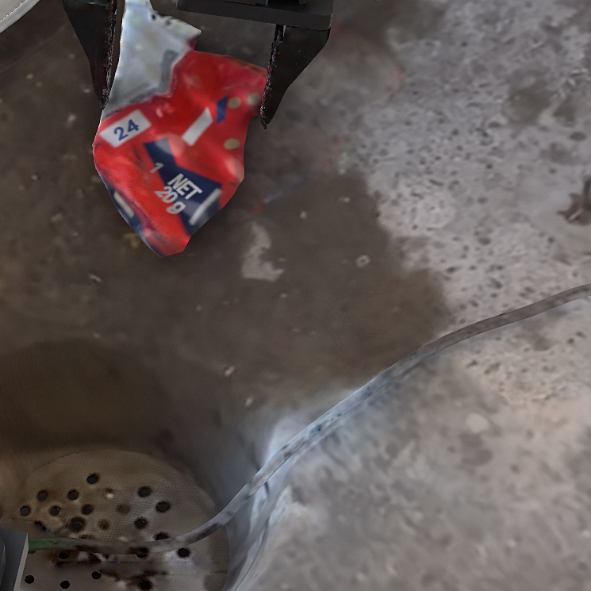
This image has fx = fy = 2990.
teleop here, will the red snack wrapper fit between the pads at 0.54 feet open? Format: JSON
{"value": true}
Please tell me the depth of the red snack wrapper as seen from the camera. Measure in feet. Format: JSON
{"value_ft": 4.6}
